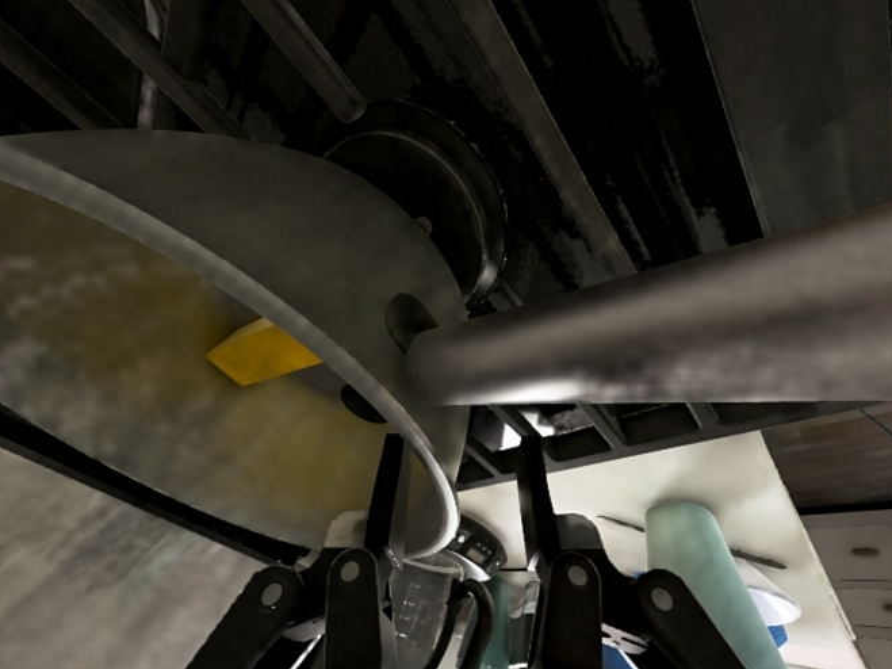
**Question:** Would a 10 cm advance of the TCP along its approach vector fall short of the surface at (427, 44)?
**Answer:** yes

**Question:** What lateral correction lines the TCP up with the surface at (755, 35)?
**Answer:** 7.7 cm to the right

**Question:** Distance the end effector must still advance to come level with the surface at (182, 19)?
**Answer:** 9.7 cm

**Question:** What's the approach distance from the fingertips to the surface at (755, 35)?
**Answer:** 5.2 cm

**Question:** Need the left-right offset of the surface at (182, 19) wrt the fingertips.
**Answer:** 9.9 cm to the left

